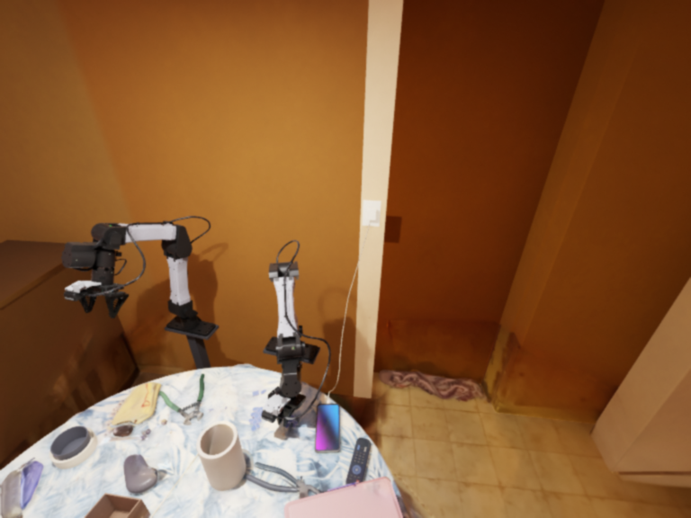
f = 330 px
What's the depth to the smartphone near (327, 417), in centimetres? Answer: Looks like 107.9 cm.
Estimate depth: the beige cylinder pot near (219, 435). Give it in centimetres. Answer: 92.1 cm from the camera.
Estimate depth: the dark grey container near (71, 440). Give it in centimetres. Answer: Approximately 100.6 cm.
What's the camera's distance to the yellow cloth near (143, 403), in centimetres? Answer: I'd estimate 107.7 cm.
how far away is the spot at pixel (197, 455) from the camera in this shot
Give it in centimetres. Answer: Estimated at 97.8 cm.
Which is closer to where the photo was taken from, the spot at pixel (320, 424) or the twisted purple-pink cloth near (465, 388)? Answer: Should be the spot at pixel (320, 424).
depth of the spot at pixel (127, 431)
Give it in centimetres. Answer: Roughly 102.8 cm.
